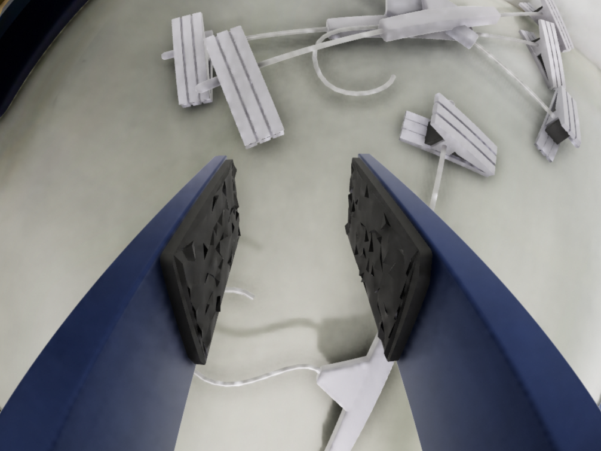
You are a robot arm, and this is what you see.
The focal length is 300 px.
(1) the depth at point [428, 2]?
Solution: approximately 12.5 centimeters
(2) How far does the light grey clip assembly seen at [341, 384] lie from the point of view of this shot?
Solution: approximately 11.3 centimeters
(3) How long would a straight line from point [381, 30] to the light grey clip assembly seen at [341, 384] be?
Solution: approximately 16.8 centimeters
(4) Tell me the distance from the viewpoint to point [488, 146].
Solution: approximately 13.3 centimeters
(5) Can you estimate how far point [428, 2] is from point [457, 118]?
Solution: approximately 7.5 centimeters
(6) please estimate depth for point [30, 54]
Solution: approximately 14.7 centimeters
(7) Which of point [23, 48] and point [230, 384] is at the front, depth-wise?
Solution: point [230, 384]
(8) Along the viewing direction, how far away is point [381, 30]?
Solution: approximately 12.4 centimeters
